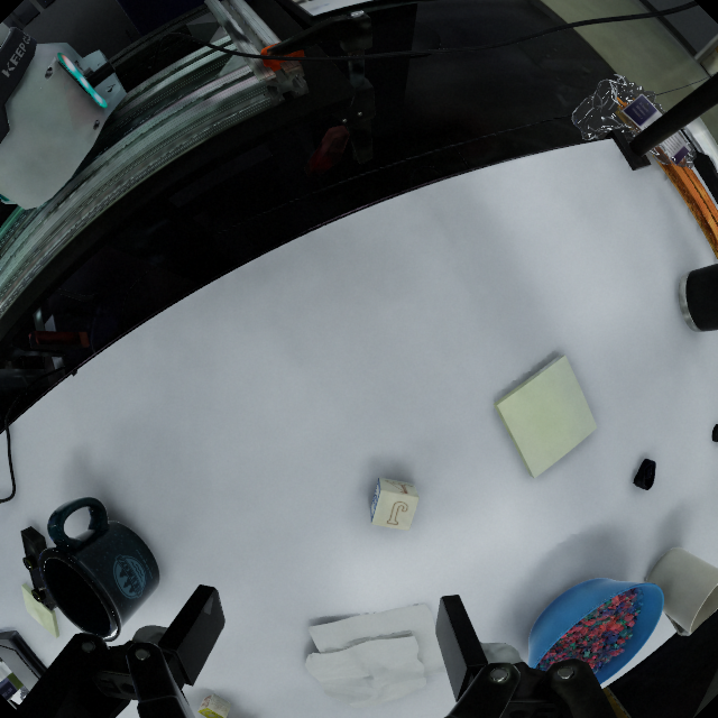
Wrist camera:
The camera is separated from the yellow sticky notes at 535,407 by 25 cm.
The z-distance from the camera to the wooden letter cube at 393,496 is 23 cm.
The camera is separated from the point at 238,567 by 26 cm.
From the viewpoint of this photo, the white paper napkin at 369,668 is 25 cm away.
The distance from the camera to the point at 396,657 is 25 cm.
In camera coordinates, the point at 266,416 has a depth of 26 cm.
